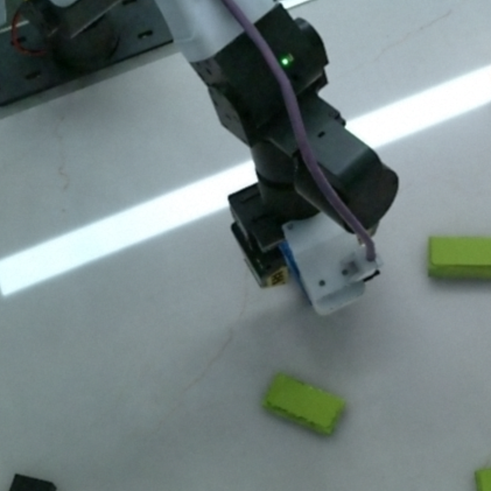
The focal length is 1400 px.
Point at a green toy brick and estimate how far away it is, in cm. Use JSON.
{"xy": [301, 405], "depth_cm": 118.2}
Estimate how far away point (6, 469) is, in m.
1.160
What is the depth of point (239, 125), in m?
1.000
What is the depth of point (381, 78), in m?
1.332
